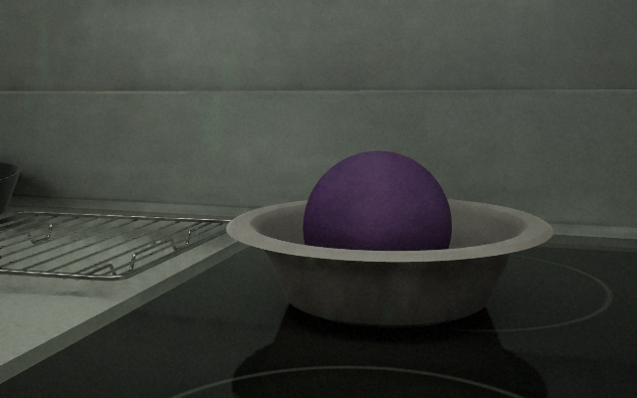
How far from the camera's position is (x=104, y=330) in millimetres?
337

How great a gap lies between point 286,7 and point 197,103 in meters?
0.103

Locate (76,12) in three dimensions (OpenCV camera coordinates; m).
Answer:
(-0.206, -0.159, 0.666)

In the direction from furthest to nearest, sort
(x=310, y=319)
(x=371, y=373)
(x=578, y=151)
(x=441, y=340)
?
1. (x=578, y=151)
2. (x=310, y=319)
3. (x=441, y=340)
4. (x=371, y=373)

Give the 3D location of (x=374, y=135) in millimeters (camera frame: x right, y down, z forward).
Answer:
(42, -47, 579)

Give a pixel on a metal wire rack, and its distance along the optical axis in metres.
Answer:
[133, 218], 0.559 metres

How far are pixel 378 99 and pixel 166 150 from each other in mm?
182

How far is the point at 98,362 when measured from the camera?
0.987 feet

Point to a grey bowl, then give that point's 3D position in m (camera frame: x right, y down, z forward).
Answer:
(438, 295), at (0.049, 0.040, 0.322)

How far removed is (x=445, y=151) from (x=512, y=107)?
56 millimetres

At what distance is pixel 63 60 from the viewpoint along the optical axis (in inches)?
26.69

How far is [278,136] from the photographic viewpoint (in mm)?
604

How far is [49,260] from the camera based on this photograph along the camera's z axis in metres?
0.443

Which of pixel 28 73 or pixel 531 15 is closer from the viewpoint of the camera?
pixel 531 15

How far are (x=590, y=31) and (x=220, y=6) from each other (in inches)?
11.04

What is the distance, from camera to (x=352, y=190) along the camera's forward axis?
34.3 cm

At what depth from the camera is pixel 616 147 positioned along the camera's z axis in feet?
1.725

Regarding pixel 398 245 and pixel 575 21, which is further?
pixel 575 21

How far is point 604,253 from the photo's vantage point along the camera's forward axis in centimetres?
46.6
